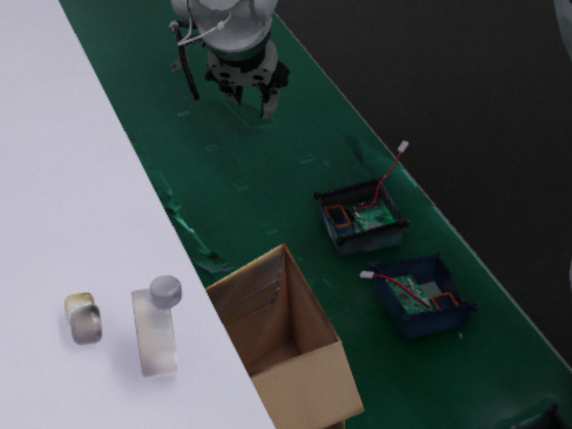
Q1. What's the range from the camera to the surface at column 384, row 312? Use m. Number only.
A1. 1.20

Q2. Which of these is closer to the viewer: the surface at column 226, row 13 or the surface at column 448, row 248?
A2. surface at column 226, row 13

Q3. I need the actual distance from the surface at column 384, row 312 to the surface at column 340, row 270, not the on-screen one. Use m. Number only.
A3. 0.09

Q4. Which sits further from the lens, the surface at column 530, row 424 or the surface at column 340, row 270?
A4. surface at column 340, row 270

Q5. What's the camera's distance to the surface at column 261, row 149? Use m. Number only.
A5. 1.45

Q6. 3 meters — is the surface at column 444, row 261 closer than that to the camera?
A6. Yep.

